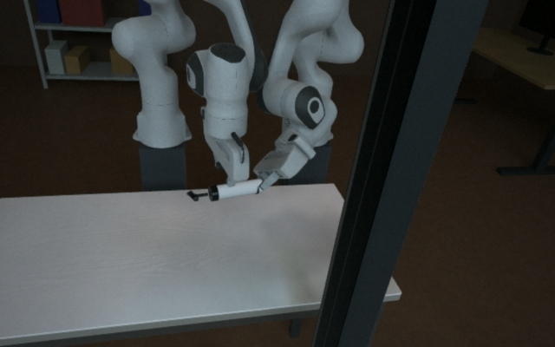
the white air pump at (221, 189) depth estimate (inches): 37.6
point (182, 198) distance from lens (inches): 47.3
point (170, 299) depth estimate (inches): 35.3
real distance the white air pump at (221, 189) to point (206, 278) (inches): 8.4
point (206, 278) z distance from camera (inches): 37.6
